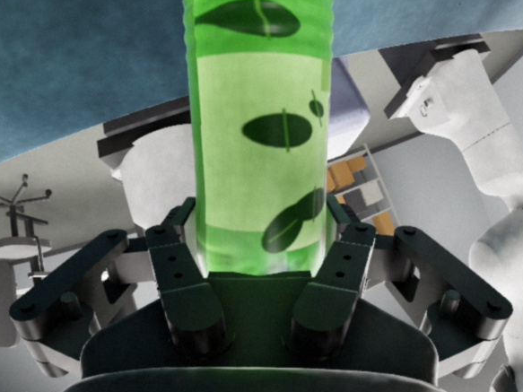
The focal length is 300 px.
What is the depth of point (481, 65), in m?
0.39
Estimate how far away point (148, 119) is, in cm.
33.9
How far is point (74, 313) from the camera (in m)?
0.07
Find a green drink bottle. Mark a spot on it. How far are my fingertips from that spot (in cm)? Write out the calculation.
Where the fingertips would meet: pixel (261, 215), depth ≈ 15.2 cm
Green drink bottle: pixel (278, 58), depth ≈ 9.5 cm
Forward = object depth - fingertip depth = 9.5 - 15.2 = -5.7 cm
Right of the fingertips ≈ 0.4 cm
Down from the fingertips ≈ -6.3 cm
Total distance = √(forward² + right² + down²) = √((-5.7)² + 0.4² + (-6.3)²) = 8.5 cm
